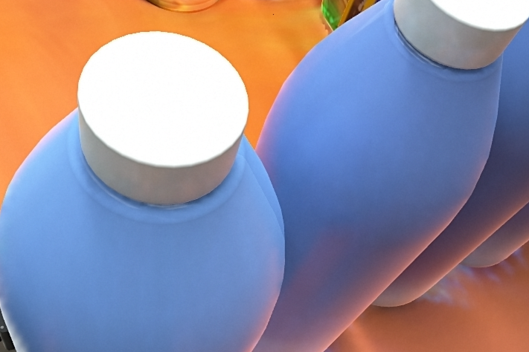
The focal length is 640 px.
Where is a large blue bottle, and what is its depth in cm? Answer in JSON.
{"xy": [401, 83], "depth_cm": 20.0}
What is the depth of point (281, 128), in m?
0.24
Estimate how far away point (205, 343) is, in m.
0.18
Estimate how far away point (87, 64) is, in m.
0.14
